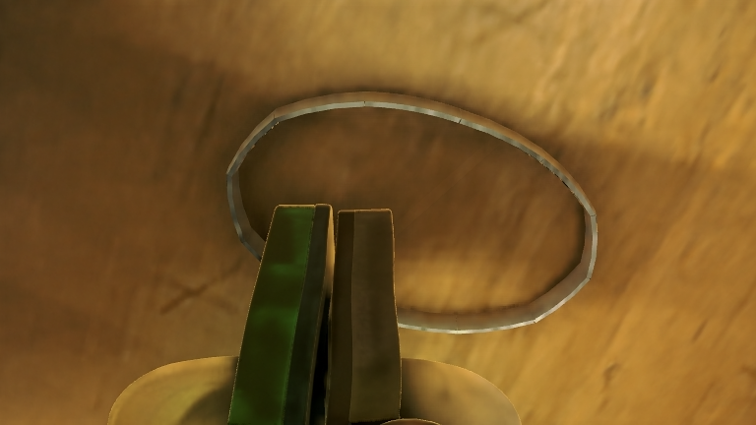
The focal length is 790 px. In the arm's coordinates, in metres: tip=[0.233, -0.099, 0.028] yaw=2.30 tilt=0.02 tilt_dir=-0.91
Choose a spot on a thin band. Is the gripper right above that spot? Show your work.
Thin band: pixel (232, 182)
Going straight down, the gripper lands at: (343, 198)
Error right in the picture ~ -0.017 m
Error up in the picture ~ 0.005 m
Picture right, in the arm's axes = (cos(yaw), sin(yaw)) = (cos(2.30), sin(2.30)) = (-0.666, 0.746)
Picture up, in the arm's axes = (-sin(yaw), cos(yaw)) = (-0.746, -0.666)
Move = error right * picture right + error up * picture up = -0.017 * (-0.666, 0.746) + 0.005 * (-0.746, -0.666) = (0.008, -0.016) m
New position = tip + move = (0.233, -0.099) + (0.008, -0.016) = (0.241, -0.115) m
Length of the move = sqrt(0.008**2 + (-0.016)**2) = 0.018 m
Lined up (within 0.02 m)? 0.018 < 0.02, so yes
